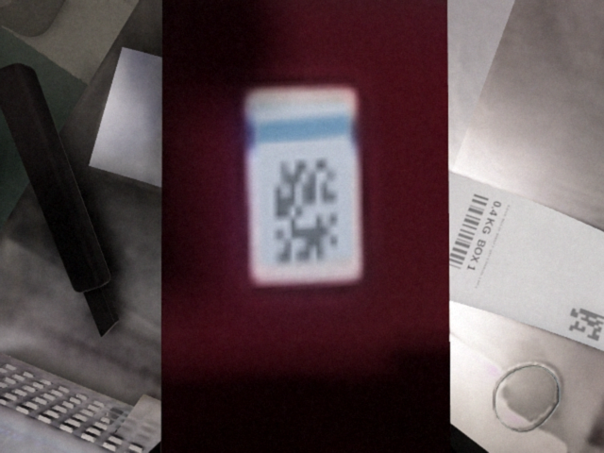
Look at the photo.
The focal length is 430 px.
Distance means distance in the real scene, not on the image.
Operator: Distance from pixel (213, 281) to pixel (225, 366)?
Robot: 0.016 m
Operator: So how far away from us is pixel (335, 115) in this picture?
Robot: 0.079 m
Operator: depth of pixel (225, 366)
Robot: 0.079 m
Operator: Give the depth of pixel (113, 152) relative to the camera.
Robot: 0.268 m
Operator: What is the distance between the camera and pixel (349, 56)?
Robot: 0.079 m
